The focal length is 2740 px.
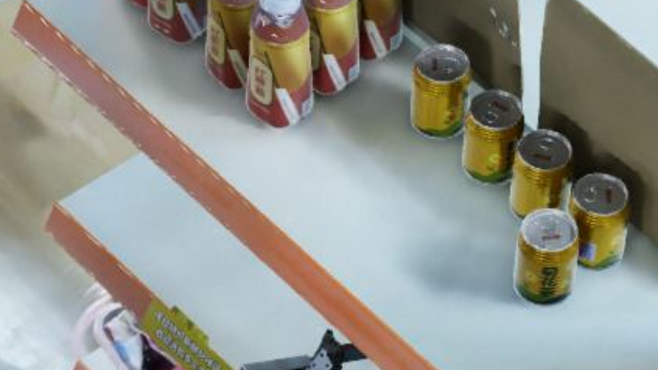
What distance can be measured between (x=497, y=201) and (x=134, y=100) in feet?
1.396

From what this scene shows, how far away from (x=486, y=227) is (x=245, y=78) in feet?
1.086

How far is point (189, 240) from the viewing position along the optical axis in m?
3.422

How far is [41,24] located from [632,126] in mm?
722

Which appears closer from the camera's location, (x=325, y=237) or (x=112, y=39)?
(x=325, y=237)

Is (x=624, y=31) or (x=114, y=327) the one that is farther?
(x=114, y=327)

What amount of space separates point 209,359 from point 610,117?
669mm

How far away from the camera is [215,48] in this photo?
3053 millimetres

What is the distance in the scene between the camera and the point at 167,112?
10.041ft

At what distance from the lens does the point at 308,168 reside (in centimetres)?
300.8

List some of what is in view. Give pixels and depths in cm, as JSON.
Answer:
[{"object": "gold can", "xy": [444, 104], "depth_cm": 299.5}]

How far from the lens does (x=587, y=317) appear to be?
2874 mm

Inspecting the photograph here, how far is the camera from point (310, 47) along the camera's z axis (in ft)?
9.958

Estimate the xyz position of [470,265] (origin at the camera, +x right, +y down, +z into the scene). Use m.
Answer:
(0.151, 0.085, 2.920)

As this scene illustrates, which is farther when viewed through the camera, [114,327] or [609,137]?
[114,327]

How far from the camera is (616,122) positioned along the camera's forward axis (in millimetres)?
2882

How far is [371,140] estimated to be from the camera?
3.037 m

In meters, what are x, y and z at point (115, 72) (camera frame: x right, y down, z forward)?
(-0.241, -0.128, 3.101)
